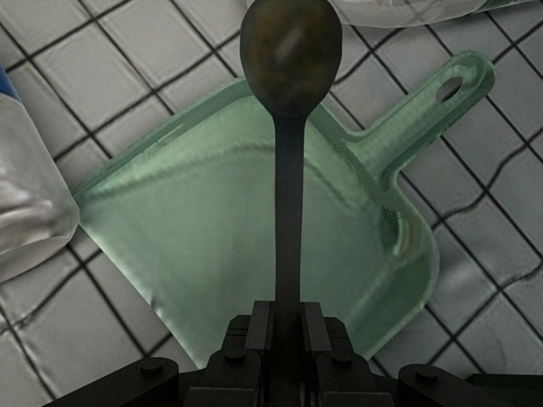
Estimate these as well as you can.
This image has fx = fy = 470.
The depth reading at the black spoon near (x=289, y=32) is 161 millimetres.
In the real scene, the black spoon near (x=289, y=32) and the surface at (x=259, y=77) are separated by 19 millimetres, point to point.
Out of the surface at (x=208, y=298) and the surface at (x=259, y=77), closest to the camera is the surface at (x=259, y=77).
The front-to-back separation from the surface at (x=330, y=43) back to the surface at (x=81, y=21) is 79 millimetres.
